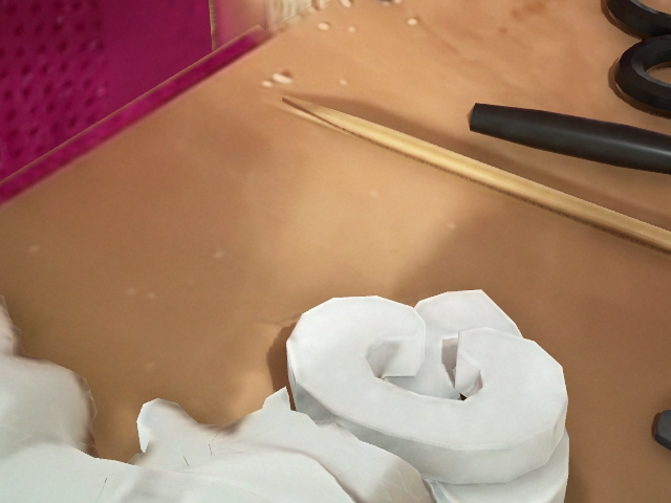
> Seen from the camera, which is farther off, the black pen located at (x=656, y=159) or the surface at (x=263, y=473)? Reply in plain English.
The black pen located at (x=656, y=159), I'd say.
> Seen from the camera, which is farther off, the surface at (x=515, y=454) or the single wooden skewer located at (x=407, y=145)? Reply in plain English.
The single wooden skewer located at (x=407, y=145), I'd say.
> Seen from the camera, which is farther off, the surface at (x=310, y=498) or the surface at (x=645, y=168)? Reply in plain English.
The surface at (x=645, y=168), I'd say.
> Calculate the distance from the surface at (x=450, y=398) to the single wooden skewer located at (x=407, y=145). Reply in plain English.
roughly 0.096 meters
